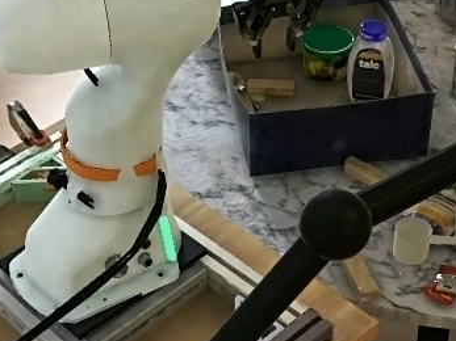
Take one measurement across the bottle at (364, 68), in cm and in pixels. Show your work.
True size: about 7.2 cm
Opposite edges: (346, 68), (393, 68)
Apparent size = 393 - 346 = 47 px
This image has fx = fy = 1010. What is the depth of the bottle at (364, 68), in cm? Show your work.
Depth = focal length * true size / apparent size = 1010 * 7.2 / 47 = 154.7 cm
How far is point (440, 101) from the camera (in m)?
1.615
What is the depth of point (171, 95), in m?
1.687
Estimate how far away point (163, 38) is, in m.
1.044
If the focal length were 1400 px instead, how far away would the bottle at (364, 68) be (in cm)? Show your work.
Depth = focal length * true size / apparent size = 1400 * 7.2 / 47 = 214.5 cm
